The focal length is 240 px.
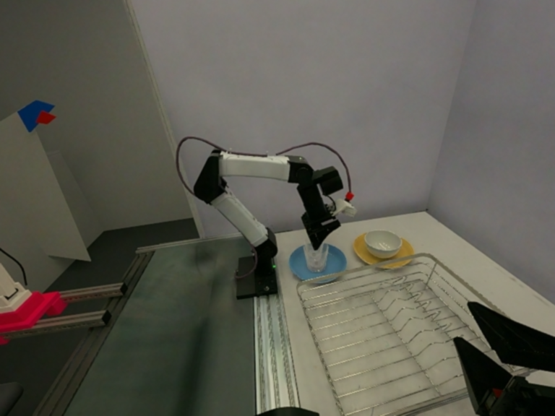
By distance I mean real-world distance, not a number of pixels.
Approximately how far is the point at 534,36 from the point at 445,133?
1.147 feet

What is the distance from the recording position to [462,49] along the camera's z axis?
783mm

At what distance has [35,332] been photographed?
67.6 cm

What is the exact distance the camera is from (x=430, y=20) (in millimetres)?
745

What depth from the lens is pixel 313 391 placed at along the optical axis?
0.50 m

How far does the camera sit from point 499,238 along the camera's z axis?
2.507 feet

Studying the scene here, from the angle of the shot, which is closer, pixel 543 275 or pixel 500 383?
pixel 500 383

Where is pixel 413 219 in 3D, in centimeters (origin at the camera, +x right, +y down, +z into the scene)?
(58.2, 4.8, 100.8)

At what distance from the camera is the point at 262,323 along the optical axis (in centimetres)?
64.7

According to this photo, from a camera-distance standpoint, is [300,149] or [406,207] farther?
[406,207]

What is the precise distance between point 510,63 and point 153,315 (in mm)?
1249

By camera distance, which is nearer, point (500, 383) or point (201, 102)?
point (500, 383)

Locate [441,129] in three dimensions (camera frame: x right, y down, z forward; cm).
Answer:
(63.6, -30.3, 91.2)

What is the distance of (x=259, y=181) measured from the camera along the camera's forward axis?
38.47 inches

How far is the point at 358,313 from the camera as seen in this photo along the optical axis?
2.125 ft

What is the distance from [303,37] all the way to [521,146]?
716 mm

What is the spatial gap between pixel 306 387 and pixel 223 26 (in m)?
1.01
